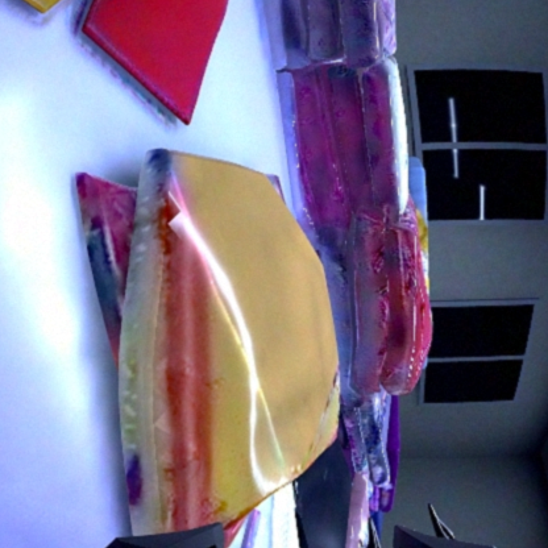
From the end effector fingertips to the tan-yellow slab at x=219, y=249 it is 17.4 cm.
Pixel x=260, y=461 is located 9.3 cm from the end effector's fingertips.
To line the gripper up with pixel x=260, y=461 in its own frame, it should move 3.8 cm left and 1.1 cm up.
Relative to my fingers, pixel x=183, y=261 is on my left.
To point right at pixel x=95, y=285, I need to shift 12.3 cm left and 13.3 cm up.
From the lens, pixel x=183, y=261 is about 18.7 cm away.
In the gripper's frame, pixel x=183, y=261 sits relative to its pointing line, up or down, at 14.7 cm up.
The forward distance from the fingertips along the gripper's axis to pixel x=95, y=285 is 0.8 cm.
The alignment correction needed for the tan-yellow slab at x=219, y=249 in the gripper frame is 5.6 cm left and 15.9 cm up.
